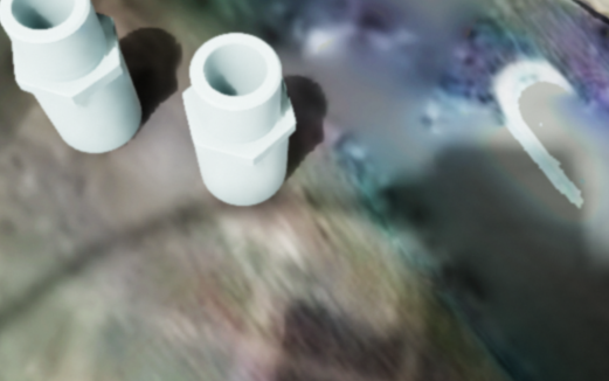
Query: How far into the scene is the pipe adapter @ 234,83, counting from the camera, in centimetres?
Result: approx. 19.0 centimeters
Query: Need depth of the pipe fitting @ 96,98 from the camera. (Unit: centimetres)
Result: approx. 19.5 centimeters
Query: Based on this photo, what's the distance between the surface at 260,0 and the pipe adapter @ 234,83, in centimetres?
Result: approx. 8.0 centimeters
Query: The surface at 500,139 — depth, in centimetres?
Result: approx. 23.6 centimeters
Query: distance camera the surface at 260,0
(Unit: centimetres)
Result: approx. 25.6 centimeters
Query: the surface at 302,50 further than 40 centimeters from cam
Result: no
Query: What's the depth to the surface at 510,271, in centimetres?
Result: approx. 21.5 centimeters
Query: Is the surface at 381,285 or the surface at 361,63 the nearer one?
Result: the surface at 381,285
